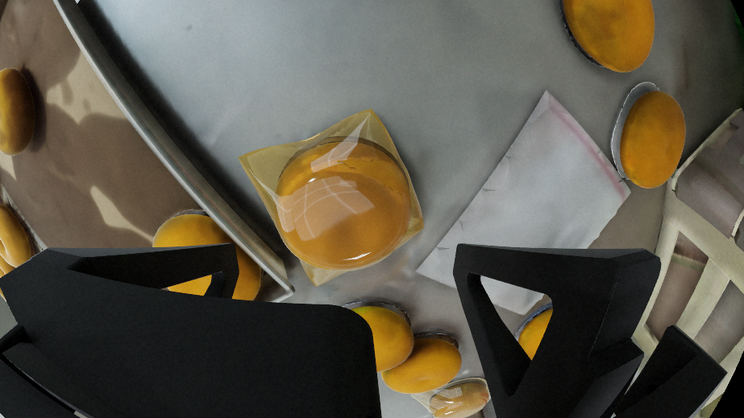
Counting only the direction the gripper points, the packed round pastry at [348, 219] is ahead of the jaw tips by 4.3 cm.
Counting only the direction the gripper points, the yellow donut at [18, 128] is ahead of the jaw tips by 3.4 cm.
Counting only the direction the gripper points, the round golden-orange bun at [613, 37] is ahead of the jaw tips by 2.3 cm.
Counting only the direction the gripper points, the donut at [18, 243] is ahead of the jaw tips by 6.4 cm.
Counting only the direction the gripper points, the point at [31, 212] is ahead of the jaw tips by 8.2 cm.
Counting only the direction the gripper points, the point at [468, 65] is ahead of the jaw tips by 6.4 cm.
In the eye-in-hand camera, the up/down gap between the gripper's aim and the donut at [18, 243] is 5.3 cm down.
